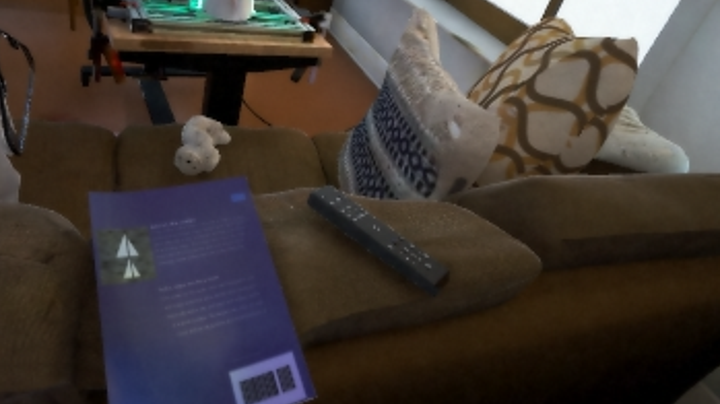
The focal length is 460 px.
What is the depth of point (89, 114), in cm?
205.6
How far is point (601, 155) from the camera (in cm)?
116.9
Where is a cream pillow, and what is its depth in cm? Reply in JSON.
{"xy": [419, 97], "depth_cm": 96.3}
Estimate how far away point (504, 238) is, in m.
0.600
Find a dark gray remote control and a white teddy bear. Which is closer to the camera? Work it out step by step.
Dark gray remote control: pixel (403, 250), depth ≈ 50.9 cm
White teddy bear: pixel (203, 141), depth ≈ 113.5 cm
Depths: 50.9 < 113.5
Answer: dark gray remote control
